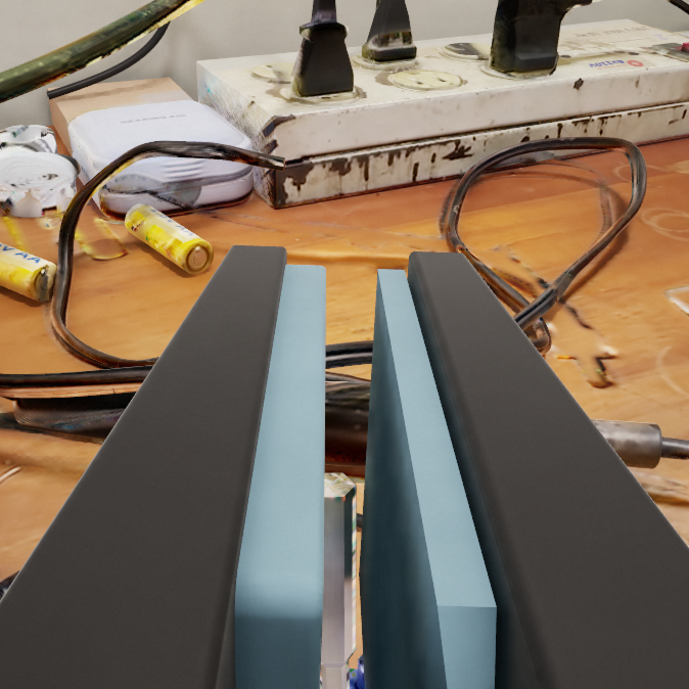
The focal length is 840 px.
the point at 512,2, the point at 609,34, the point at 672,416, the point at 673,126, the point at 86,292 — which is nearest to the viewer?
the point at 672,416

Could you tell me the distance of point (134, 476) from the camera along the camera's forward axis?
0.033 metres

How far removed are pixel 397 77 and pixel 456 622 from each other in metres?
0.409

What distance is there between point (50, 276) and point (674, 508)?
21.6cm

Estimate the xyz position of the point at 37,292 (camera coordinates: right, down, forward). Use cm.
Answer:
(-10.8, -1.8, 29.6)

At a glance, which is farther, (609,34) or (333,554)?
(609,34)

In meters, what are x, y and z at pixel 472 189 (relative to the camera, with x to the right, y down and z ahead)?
(0.061, -0.074, 0.408)

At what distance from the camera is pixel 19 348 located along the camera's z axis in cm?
27.6

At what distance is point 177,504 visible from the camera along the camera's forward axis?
0.031m

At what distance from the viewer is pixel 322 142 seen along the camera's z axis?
0.373 metres

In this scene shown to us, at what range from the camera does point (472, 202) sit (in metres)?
0.394

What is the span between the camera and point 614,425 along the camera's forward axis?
0.217m

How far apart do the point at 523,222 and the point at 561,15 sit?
4.58 inches

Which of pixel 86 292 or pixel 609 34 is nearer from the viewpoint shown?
pixel 86 292

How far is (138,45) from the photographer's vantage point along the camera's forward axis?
0.467 meters

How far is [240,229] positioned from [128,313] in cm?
8.0

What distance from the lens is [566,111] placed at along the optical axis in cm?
43.2
